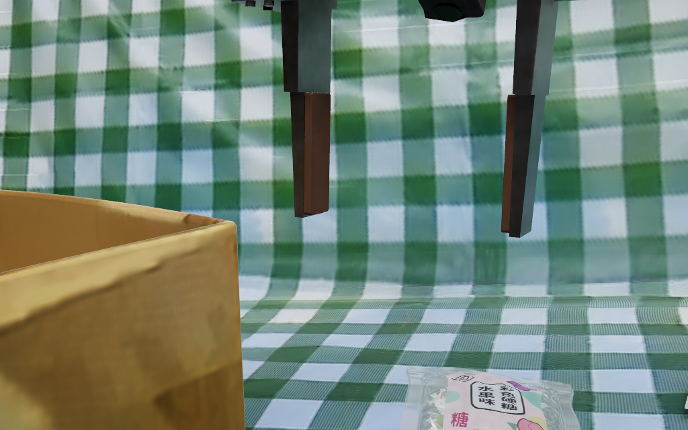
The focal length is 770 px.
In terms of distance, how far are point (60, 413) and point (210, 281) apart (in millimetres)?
81

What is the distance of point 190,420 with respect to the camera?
32.9 cm

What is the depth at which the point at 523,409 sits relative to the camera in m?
0.343

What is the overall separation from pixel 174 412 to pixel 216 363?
0.091 feet

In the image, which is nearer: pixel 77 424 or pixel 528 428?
pixel 77 424

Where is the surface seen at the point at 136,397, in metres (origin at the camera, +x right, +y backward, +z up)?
(-0.082, -0.305, -0.072)

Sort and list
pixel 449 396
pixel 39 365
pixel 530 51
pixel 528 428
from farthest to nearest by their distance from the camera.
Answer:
pixel 449 396 → pixel 528 428 → pixel 39 365 → pixel 530 51

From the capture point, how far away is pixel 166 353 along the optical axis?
1.033ft

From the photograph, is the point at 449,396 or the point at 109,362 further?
the point at 449,396

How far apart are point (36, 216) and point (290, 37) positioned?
24.3 cm

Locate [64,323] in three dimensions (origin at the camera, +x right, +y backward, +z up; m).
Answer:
(-0.100, -0.277, -0.039)

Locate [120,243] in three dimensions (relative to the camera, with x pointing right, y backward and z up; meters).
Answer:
(-0.114, -0.395, -0.015)

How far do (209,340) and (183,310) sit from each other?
0.022 metres

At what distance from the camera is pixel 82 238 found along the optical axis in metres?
0.420

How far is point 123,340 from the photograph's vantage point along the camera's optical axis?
298 mm

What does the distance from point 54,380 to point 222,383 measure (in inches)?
3.31

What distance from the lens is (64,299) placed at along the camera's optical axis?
0.276 metres

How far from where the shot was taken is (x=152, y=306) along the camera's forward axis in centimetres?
30.7

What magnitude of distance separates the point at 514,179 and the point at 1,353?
0.595 feet

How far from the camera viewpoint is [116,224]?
394 mm

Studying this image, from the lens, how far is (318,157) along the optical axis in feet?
0.971

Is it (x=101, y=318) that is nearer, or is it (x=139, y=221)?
(x=101, y=318)

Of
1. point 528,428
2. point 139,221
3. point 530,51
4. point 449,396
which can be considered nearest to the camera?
point 530,51
